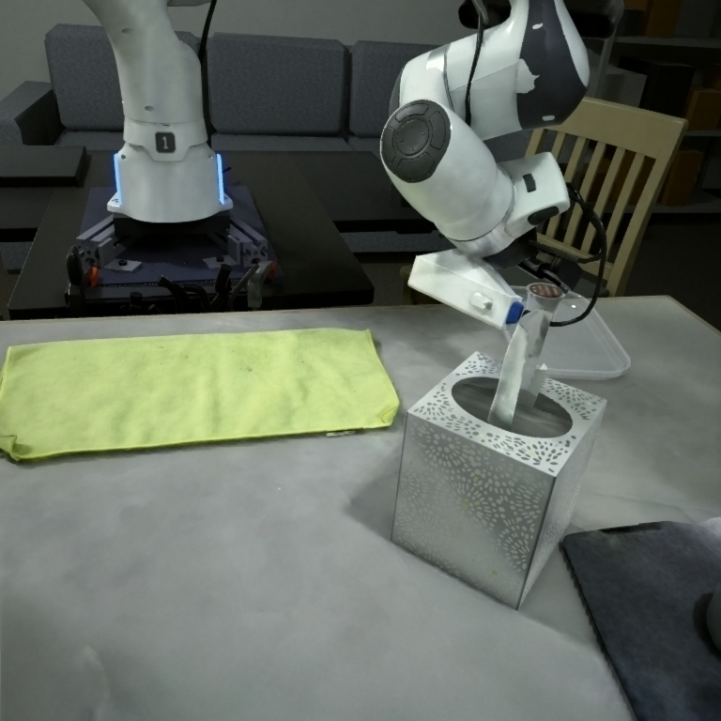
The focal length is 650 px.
* **the white tissue at (x=518, y=364)–point (x=595, y=625) distance:** 20 cm
* **the tissue box at (x=456, y=473) range from camera:** 46 cm
* **farther target (the yellow cloth at (x=297, y=381), the white tissue at (x=518, y=364)):** the yellow cloth
* **the chair at (x=597, y=120) depth from viewpoint:** 173 cm
